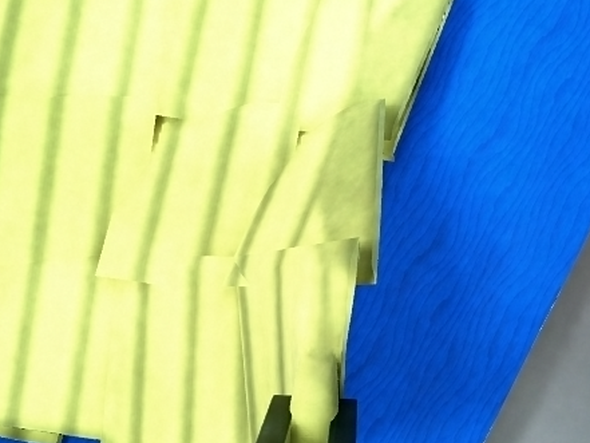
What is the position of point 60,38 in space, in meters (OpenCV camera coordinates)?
(-0.103, -0.082, 0.249)

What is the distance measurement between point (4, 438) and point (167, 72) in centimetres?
18.2

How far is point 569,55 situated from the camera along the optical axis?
0.256m

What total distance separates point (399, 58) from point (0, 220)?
0.190m

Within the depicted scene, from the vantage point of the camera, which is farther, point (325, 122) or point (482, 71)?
point (482, 71)

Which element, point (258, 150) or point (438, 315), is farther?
point (438, 315)

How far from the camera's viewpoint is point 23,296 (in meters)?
0.257

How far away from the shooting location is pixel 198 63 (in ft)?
0.814

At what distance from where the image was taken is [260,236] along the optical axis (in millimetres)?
216

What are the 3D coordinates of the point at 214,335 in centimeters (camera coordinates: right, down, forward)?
(-3.1, 4.4, 22.2)

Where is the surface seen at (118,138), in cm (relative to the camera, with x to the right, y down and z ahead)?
(-7.7, -3.7, 24.8)

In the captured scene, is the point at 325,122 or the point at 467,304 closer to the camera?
the point at 325,122

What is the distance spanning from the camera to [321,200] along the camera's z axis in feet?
0.670

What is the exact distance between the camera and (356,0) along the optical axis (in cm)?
24.3

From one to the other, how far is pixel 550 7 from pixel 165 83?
7.65 inches

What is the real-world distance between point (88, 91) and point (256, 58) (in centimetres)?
7.5

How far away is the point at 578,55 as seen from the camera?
0.256 m

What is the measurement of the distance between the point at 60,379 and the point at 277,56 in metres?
0.170

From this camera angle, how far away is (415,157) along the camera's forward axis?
260mm

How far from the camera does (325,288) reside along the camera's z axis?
6.39 inches

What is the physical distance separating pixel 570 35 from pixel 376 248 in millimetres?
175
